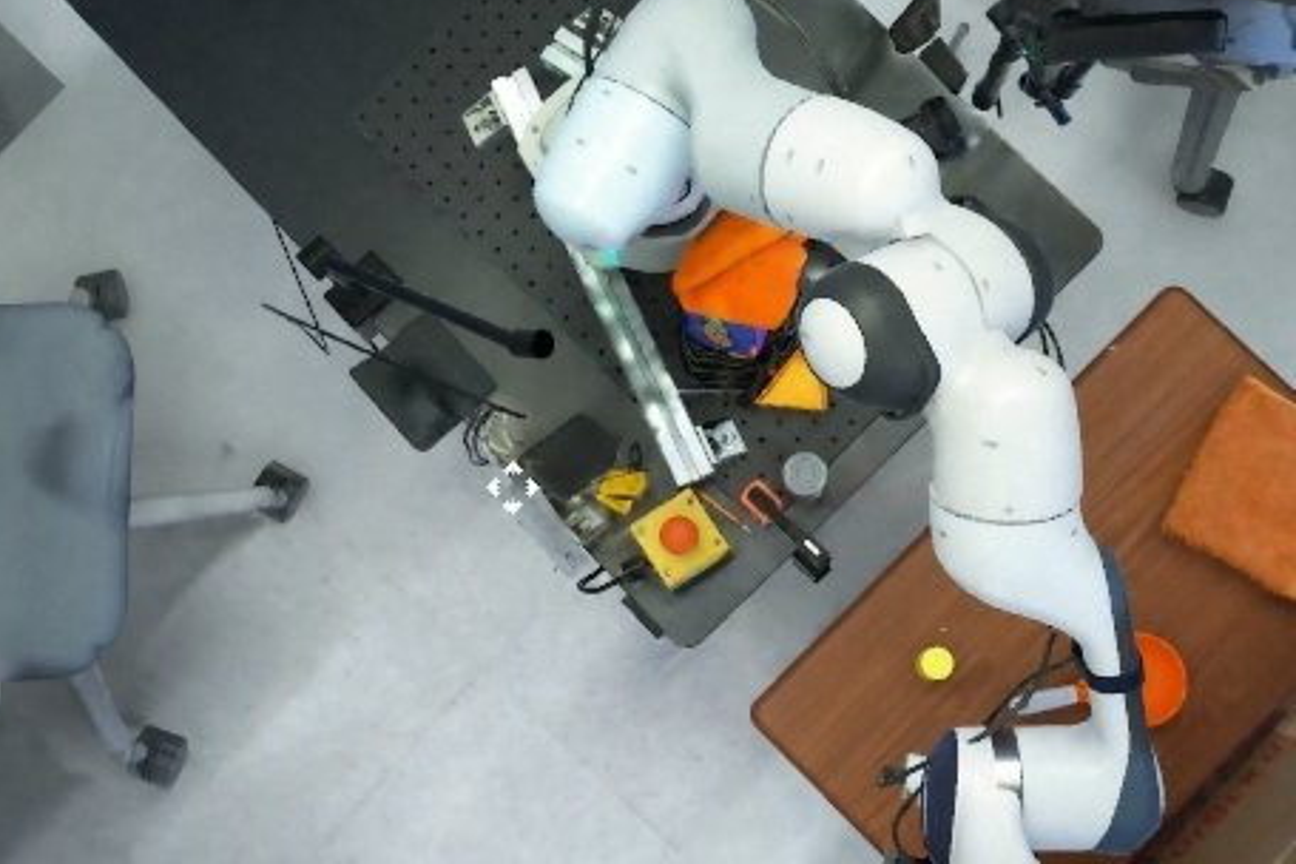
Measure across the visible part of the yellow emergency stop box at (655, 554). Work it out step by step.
True size: about 10.2 cm
Edge pixels: (625, 575), (710, 519)
Size in the image = sqrt((710 - 625)^2 + (575 - 519)^2) = 102 px
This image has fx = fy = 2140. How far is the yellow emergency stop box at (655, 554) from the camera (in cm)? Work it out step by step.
Depth = focal length * true size / size in the image = 2140 * 10.2 / 102 = 214.0 cm
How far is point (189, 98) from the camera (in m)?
2.266
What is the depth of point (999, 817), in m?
1.628
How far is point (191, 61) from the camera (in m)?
2.273
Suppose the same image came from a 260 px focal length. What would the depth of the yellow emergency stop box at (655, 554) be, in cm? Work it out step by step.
Depth = focal length * true size / size in the image = 260 * 10.2 / 102 = 26.0 cm
